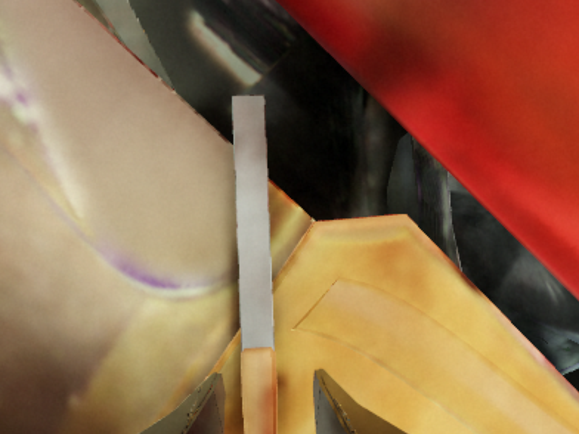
The distance between the lens and the silver file located at 265,357 is 15.3 centimetres.
Of the surface at 368,27 and the surface at 576,149, nearest the camera position is the surface at 576,149.
The depth of the surface at 241,269 is 16.0 centimetres.
Looking at the surface at 398,157 and the surface at 427,34, what sits nearer the lens is the surface at 427,34.
The surface at 557,239 is at a depth of 16.0 centimetres.
Looking through the camera, the surface at 545,341 is about 75.9 centimetres away.
